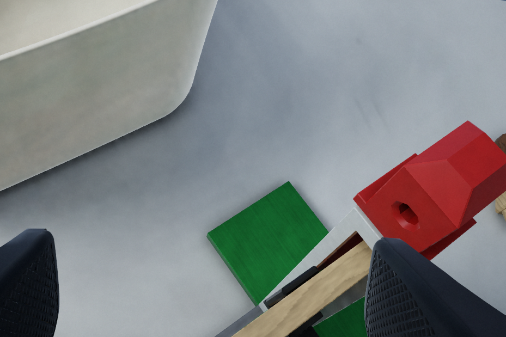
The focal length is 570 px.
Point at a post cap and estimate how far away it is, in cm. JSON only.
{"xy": [439, 182], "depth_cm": 15.4}
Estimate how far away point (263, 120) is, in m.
0.398
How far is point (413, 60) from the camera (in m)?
0.441
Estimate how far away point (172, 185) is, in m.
0.366
